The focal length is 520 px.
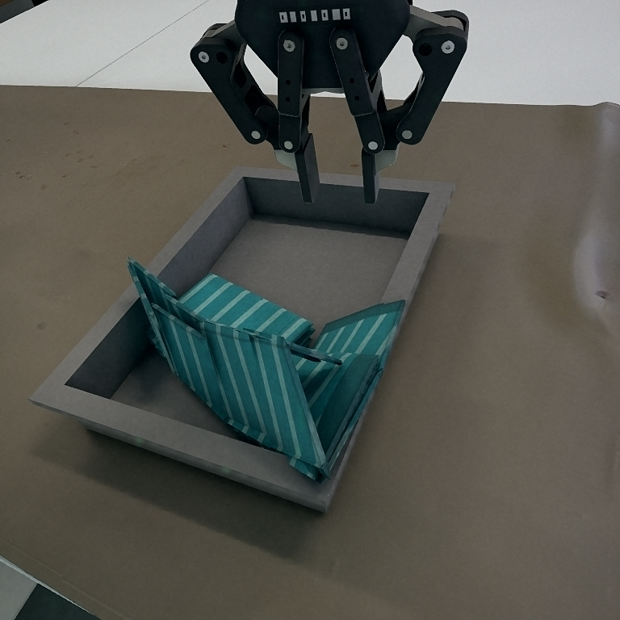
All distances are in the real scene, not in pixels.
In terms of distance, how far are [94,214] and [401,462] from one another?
1.920ft

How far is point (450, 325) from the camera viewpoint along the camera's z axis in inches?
19.73

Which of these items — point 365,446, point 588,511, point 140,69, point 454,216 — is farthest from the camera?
point 140,69

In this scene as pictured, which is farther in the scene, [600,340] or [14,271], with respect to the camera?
[14,271]

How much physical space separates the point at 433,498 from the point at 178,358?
24.1cm

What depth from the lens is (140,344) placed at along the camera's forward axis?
52.8 cm

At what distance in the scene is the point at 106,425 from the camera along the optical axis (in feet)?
1.35

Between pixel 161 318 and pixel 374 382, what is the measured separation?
0.19m

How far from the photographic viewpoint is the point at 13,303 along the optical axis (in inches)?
25.39

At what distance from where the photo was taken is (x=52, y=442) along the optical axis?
484 millimetres

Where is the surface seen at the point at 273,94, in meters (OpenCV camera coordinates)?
(-0.068, -0.399, 0.962)

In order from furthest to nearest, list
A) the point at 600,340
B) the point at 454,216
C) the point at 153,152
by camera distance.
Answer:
the point at 153,152 > the point at 454,216 > the point at 600,340

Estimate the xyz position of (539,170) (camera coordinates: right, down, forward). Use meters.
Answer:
(0.287, -0.174, 0.652)

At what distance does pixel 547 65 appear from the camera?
2.803 ft

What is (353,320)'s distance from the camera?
0.46 meters

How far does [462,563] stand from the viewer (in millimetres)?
353

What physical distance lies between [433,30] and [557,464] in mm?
315

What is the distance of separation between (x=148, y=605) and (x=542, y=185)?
595 mm

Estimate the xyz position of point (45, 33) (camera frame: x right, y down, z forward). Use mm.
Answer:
(-791, -828, 1560)

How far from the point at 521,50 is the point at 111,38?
3.492 ft

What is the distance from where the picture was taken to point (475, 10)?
3.564ft

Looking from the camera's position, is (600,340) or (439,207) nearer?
(600,340)

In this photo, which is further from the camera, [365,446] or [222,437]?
[365,446]
